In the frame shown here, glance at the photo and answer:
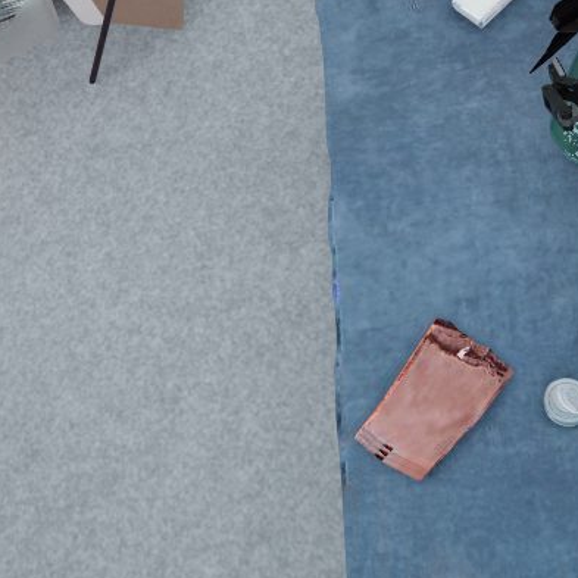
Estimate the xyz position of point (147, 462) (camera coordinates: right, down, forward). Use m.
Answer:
(-0.290, 0.354, 2.080)

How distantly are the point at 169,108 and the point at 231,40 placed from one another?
0.737ft

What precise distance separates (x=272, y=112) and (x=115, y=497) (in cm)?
91.5

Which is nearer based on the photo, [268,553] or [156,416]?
[268,553]

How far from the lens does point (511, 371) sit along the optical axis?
1.22m

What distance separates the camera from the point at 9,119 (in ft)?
8.07

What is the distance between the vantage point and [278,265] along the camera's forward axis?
2.16m

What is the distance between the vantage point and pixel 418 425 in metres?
1.21

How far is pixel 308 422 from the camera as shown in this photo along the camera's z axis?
2030 millimetres

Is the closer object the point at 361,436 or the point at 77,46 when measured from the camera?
the point at 361,436

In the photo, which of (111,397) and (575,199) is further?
(111,397)

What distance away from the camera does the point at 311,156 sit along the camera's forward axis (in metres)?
2.23

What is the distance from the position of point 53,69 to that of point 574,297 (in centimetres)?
166.0

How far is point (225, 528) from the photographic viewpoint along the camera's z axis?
2.00 m

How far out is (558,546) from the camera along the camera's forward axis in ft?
3.77

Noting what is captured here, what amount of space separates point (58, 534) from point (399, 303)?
110.9 cm

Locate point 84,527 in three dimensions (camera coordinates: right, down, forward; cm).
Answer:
(-41.6, 48.1, 206.5)
